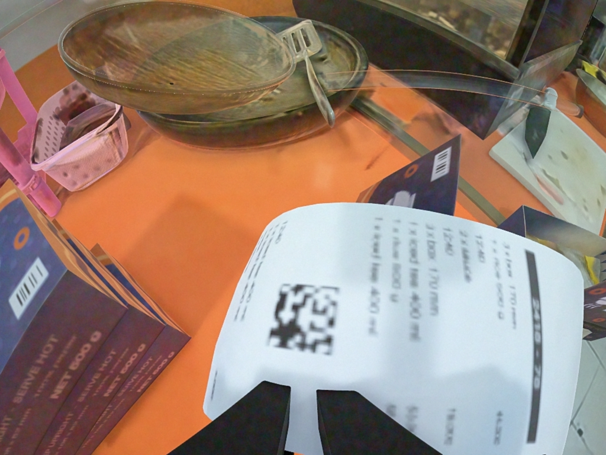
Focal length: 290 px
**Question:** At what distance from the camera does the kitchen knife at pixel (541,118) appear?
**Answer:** about 39.0 cm

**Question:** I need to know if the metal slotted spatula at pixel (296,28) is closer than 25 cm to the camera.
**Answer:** no

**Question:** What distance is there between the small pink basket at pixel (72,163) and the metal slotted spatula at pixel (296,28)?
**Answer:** about 40.8 cm

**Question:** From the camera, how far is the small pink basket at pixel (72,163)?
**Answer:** about 27.1 cm

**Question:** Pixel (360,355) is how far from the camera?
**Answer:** about 7.0 cm

